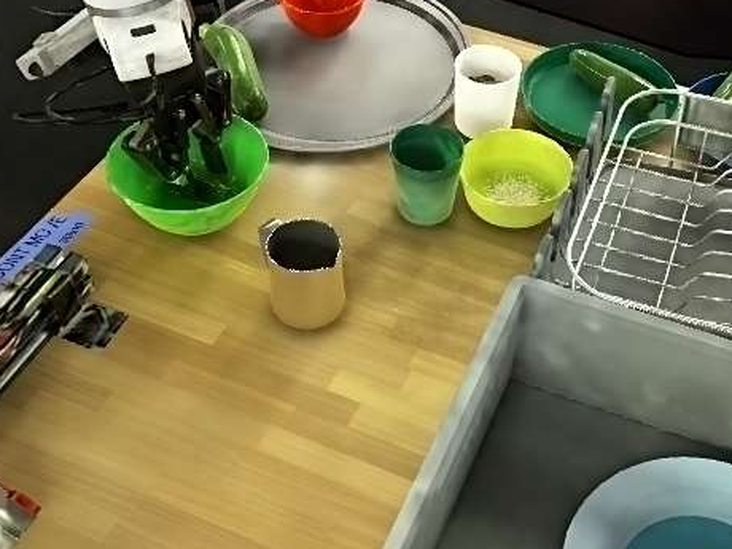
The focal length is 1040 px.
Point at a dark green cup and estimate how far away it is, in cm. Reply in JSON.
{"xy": [438, 156], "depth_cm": 108.7}
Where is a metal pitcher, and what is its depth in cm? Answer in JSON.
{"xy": [319, 264], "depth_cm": 101.0}
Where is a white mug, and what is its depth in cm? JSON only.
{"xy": [481, 116], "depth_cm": 114.8}
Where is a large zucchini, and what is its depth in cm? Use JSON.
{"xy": [228, 50], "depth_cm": 119.9}
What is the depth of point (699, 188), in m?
1.102
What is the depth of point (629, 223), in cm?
106.5
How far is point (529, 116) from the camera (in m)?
1.212
